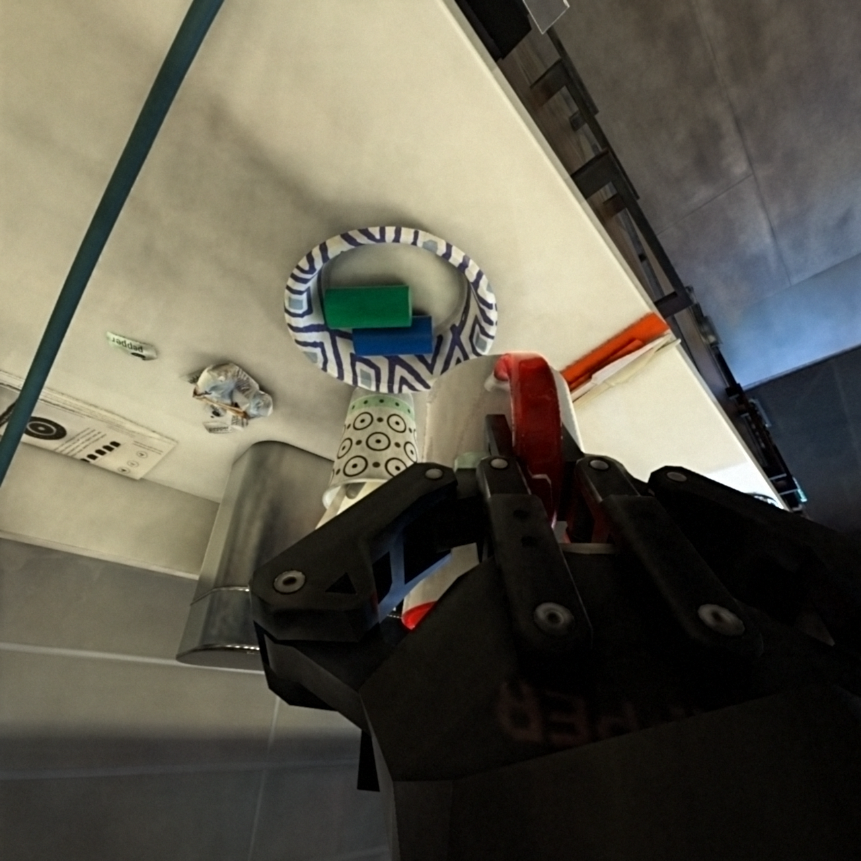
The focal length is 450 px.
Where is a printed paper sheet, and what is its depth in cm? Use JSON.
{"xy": [111, 436], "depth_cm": 49.5}
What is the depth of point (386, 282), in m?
0.330
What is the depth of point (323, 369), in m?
0.354
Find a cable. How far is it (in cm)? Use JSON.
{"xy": [136, 156], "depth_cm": 20.4}
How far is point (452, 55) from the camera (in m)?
0.221
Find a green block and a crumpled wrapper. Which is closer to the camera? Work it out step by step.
Green block: pixel (342, 304), depth ≈ 31.5 cm
Crumpled wrapper: pixel (249, 405), depth ≈ 40.5 cm
Compare the depths: 31.5 < 40.5
Answer: green block
